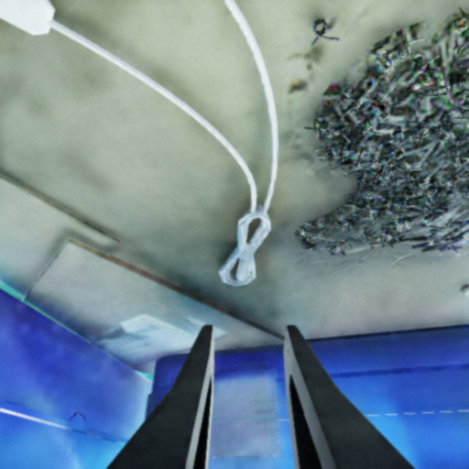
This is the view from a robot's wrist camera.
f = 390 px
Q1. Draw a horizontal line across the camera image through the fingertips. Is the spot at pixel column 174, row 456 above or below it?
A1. Below.

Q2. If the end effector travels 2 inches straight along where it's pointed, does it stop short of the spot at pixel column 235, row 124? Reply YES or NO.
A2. NO.

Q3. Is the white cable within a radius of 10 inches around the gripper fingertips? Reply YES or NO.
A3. YES.

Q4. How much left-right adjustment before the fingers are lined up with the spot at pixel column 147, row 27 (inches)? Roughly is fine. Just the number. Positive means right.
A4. -1

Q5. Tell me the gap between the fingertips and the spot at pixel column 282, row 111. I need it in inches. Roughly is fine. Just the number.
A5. 3

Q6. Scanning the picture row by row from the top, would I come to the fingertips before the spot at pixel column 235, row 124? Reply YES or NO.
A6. NO.

